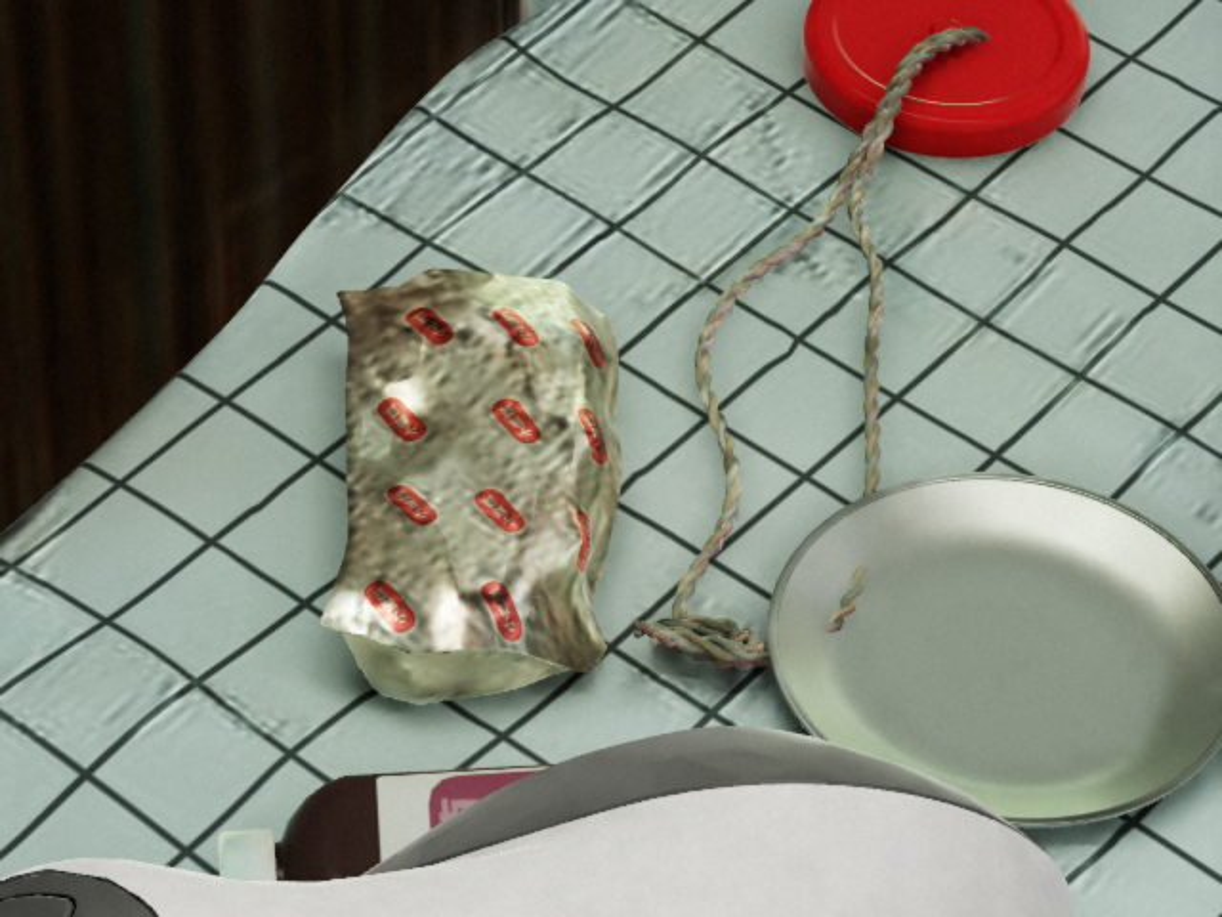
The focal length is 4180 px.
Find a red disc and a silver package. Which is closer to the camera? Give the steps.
Red disc: at (949, 83), depth ≈ 133.8 cm
Silver package: at (464, 514), depth ≈ 116.2 cm
Compare the depths: 116.2 < 133.8
Closer to the camera: silver package
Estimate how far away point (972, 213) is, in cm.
131.8
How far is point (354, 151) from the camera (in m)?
1.409
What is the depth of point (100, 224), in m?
1.343
